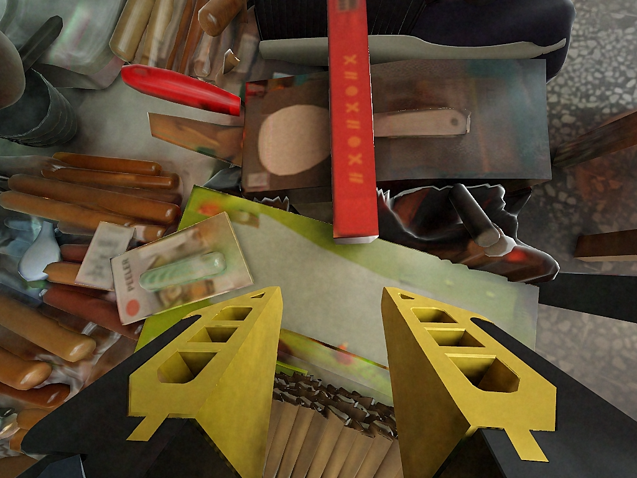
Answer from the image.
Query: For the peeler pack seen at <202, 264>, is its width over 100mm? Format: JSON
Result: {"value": false}
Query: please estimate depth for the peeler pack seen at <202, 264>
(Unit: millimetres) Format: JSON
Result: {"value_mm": 178}
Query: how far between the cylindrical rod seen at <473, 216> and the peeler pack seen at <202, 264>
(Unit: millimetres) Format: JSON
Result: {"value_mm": 222}
